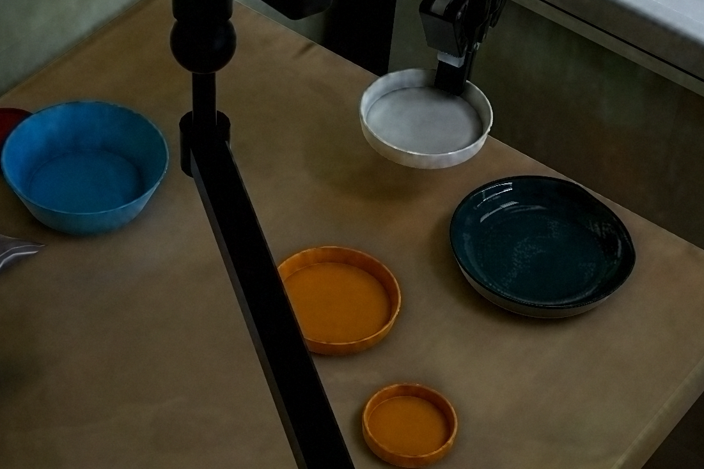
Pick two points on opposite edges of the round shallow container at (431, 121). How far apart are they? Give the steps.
Physical span ≈ 9.5 cm
Opposite edges: (361, 96), (485, 140)
Span in pixels = √((485 − 361)² + (140 − 96)²) = 132 px
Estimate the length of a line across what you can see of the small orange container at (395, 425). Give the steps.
Physical span ≈ 5.9 cm
Opposite edges: (362, 425), (457, 425)
Span in pixels = 457 − 362 = 95 px
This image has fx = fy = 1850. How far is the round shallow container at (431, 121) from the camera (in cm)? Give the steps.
Distance from the camera = focal length × physical span ÷ span in pixels = 1850 × 9.5 ÷ 132 = 133.1 cm
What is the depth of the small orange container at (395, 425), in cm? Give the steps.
Distance from the camera = focal length × physical span ÷ span in pixels = 1850 × 5.9 ÷ 95 = 114.9 cm
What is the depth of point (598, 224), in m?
1.298
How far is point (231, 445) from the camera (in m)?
1.147
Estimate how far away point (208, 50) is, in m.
1.014
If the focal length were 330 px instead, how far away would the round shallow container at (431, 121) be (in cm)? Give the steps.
Distance from the camera = focal length × physical span ÷ span in pixels = 330 × 9.5 ÷ 132 = 23.8 cm
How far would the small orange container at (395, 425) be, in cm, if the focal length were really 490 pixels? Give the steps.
Distance from the camera = focal length × physical span ÷ span in pixels = 490 × 5.9 ÷ 95 = 30.4 cm
